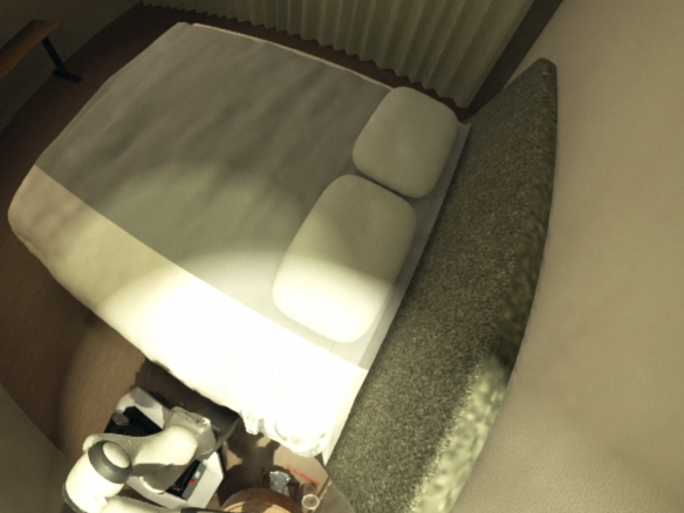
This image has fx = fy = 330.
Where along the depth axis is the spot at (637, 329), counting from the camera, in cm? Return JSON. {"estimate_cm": 37.0}
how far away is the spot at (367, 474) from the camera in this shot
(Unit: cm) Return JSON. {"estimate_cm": 76.5}
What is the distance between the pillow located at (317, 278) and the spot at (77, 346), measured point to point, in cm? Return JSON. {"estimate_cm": 167.5}
